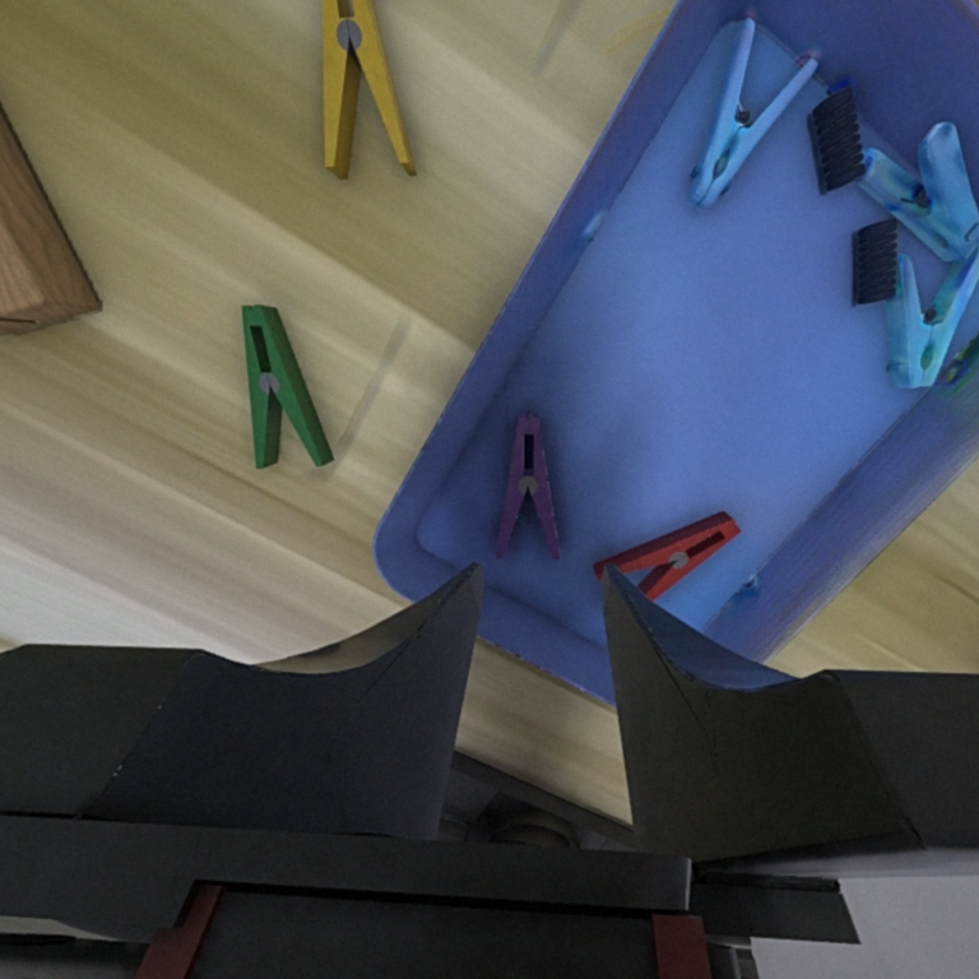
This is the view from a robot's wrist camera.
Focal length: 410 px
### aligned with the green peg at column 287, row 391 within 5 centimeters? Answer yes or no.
No.

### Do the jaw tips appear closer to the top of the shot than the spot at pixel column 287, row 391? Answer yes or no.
No.

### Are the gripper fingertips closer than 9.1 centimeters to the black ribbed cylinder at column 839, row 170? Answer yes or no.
No.

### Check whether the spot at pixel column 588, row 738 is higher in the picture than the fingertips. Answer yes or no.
No.

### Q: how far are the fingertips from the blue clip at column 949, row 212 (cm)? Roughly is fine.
19

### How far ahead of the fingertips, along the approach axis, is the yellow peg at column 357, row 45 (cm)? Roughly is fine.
13

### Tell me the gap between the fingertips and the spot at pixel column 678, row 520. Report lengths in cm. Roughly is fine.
10

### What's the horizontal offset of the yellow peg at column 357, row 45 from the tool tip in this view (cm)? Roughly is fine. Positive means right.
-7

